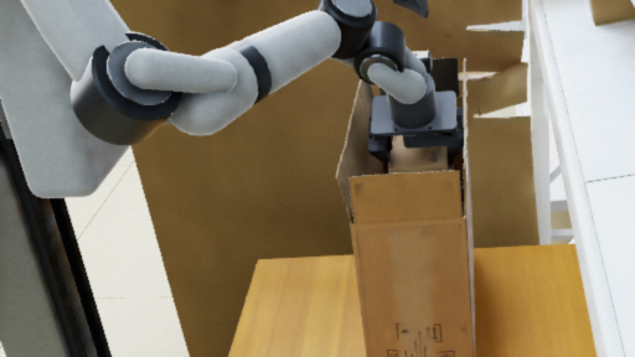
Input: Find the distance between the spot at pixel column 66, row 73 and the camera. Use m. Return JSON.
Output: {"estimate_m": 1.07}
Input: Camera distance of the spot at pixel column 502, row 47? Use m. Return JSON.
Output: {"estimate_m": 1.64}
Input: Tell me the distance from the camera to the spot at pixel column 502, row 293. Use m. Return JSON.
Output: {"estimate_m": 1.34}
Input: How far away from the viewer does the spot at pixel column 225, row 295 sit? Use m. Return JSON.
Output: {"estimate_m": 2.03}
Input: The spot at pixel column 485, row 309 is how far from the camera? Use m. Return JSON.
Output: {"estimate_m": 1.31}
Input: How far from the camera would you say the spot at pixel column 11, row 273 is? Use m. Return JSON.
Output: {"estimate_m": 1.25}
